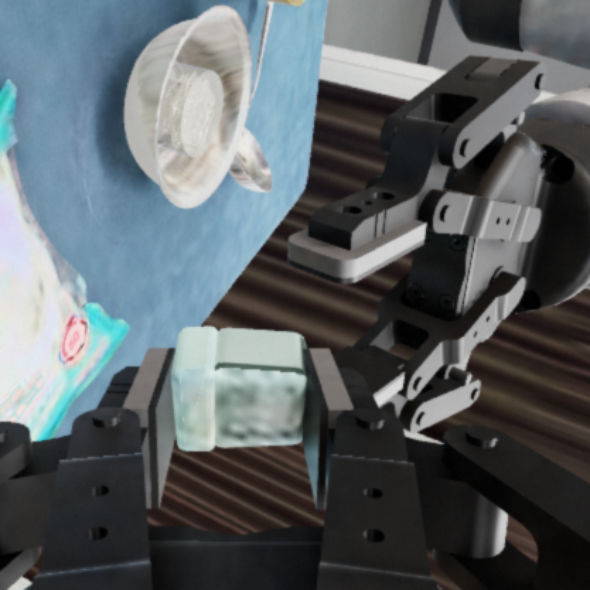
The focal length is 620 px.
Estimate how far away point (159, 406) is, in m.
0.125
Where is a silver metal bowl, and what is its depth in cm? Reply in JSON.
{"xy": [178, 174], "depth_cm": 46.0}
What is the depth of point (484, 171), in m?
0.219
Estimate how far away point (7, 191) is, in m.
0.309
